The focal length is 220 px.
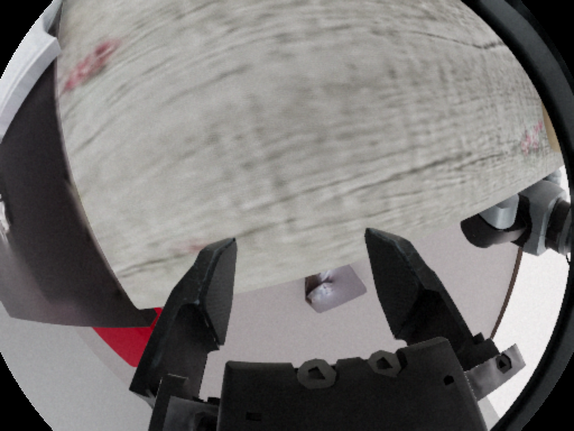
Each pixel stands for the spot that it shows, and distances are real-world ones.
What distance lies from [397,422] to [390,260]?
0.217 feet

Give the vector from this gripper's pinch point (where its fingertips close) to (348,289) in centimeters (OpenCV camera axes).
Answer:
(27.5, 32.7, 84.0)

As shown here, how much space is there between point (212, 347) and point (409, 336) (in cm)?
7.1

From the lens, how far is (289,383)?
0.022m

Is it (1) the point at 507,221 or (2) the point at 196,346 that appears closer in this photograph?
(2) the point at 196,346

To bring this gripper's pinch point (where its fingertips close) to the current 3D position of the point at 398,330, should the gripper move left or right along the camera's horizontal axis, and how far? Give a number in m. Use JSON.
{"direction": "right", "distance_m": 0.033}

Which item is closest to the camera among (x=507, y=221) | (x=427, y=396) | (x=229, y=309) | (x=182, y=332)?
(x=427, y=396)

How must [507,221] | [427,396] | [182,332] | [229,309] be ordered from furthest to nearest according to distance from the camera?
[507,221], [229,309], [182,332], [427,396]

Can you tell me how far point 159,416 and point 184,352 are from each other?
27 millimetres

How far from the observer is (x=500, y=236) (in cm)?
22.7

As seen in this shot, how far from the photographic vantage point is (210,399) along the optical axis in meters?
0.045

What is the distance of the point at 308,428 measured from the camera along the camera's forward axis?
0.053 feet

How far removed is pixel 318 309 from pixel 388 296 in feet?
3.292

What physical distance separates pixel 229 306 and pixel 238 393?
65mm

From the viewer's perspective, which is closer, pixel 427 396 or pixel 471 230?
pixel 427 396

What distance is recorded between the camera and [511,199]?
0.203 metres

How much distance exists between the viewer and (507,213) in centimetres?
20.5

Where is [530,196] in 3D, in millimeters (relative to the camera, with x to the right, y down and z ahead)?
(394, -30, 193)

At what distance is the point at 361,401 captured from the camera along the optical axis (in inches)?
0.73

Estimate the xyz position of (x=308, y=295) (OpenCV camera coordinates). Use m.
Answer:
(0.100, 0.365, 0.949)

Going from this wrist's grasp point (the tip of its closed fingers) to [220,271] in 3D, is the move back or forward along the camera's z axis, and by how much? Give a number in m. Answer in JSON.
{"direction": "back", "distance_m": 0.033}

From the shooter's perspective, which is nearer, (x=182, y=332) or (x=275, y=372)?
(x=275, y=372)

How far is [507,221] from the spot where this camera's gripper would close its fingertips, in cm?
34.0

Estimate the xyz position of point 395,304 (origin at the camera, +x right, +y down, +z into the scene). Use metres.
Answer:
(0.040, 0.033, 0.069)

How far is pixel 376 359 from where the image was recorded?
25mm

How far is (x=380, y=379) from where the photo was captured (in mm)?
21
